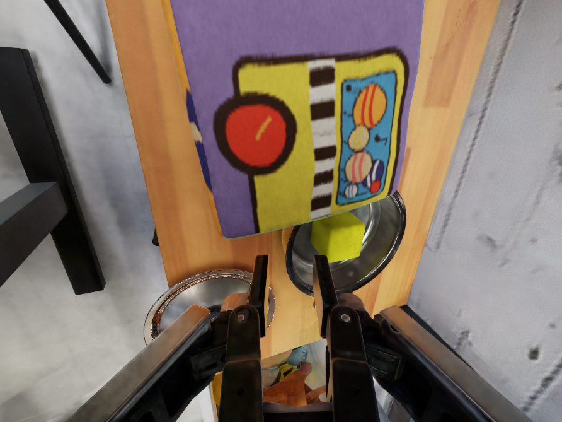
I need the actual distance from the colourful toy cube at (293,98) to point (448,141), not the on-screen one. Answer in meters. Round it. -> 0.20
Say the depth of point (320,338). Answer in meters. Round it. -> 0.27
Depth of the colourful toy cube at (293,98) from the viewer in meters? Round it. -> 0.07
